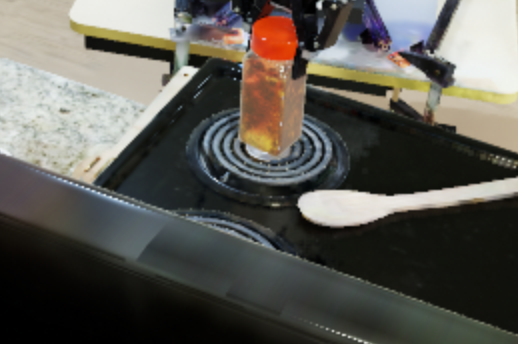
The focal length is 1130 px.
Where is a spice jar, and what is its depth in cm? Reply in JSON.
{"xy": [271, 123], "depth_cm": 125.3}
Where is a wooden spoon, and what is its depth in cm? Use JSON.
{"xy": [355, 215], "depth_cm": 123.2}
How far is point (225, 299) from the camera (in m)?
0.72
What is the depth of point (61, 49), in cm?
306.4
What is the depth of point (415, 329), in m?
0.71
